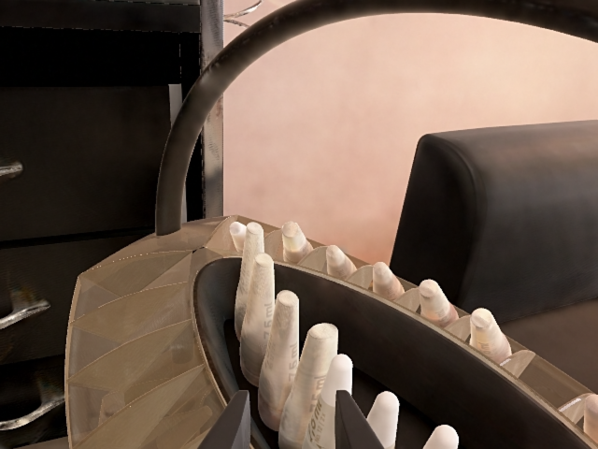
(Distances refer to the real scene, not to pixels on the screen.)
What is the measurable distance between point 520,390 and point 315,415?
4.61 inches

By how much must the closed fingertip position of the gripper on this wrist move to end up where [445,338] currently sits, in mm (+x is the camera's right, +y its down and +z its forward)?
(87, 17, 150)

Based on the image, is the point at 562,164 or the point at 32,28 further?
the point at 562,164

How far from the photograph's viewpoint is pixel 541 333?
78.0 cm

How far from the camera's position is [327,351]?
0.702 feet

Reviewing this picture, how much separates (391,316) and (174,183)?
0.558 ft

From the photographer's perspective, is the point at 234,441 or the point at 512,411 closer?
the point at 234,441

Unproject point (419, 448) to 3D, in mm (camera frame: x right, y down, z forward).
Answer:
(66, 123, 266)

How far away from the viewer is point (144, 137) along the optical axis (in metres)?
0.418

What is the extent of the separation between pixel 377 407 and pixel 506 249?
0.558 m

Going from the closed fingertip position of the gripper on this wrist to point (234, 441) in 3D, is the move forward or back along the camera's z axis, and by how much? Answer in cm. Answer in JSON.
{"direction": "back", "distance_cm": 2.9}

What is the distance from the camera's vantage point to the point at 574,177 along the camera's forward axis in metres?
0.683

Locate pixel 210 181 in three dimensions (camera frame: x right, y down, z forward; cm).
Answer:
(-8.4, -4.0, 45.9)

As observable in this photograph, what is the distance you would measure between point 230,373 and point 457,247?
475 millimetres

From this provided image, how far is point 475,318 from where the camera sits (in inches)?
10.45

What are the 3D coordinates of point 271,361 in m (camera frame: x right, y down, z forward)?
(-0.014, 0.069, 0.244)

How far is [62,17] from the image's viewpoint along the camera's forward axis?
340 mm

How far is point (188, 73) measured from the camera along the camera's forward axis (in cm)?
40.0

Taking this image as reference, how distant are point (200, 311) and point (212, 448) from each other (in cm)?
19.3

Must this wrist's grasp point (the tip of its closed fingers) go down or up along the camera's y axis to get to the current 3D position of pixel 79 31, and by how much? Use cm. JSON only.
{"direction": "up", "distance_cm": 19.3}

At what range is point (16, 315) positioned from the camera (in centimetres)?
44.1

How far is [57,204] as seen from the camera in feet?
1.381

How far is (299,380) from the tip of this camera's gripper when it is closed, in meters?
0.094

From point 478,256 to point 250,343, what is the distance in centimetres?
47.3

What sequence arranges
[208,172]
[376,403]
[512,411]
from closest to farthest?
[376,403]
[512,411]
[208,172]

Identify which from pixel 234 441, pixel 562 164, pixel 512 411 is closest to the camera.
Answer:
pixel 234 441

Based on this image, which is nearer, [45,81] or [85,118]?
[45,81]
